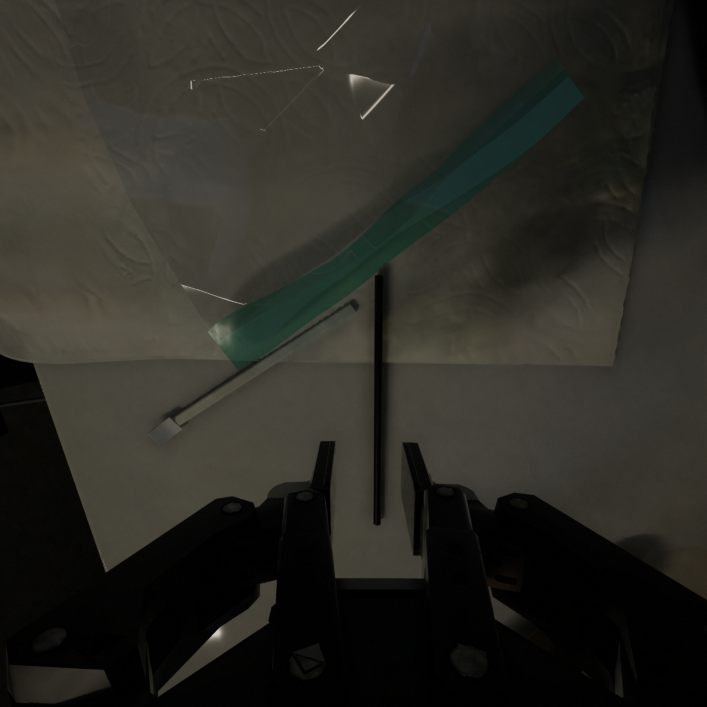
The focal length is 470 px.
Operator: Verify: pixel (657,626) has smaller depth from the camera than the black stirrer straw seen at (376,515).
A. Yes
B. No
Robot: A. Yes
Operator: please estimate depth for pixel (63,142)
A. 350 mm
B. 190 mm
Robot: B. 190 mm
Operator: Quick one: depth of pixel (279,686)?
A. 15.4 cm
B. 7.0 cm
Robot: B. 7.0 cm
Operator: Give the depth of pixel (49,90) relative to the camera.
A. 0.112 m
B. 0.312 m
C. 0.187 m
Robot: C. 0.187 m
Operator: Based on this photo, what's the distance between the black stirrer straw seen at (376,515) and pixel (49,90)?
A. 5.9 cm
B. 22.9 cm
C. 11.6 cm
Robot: B. 22.9 cm
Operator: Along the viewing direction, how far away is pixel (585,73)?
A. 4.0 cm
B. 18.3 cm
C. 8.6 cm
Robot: B. 18.3 cm
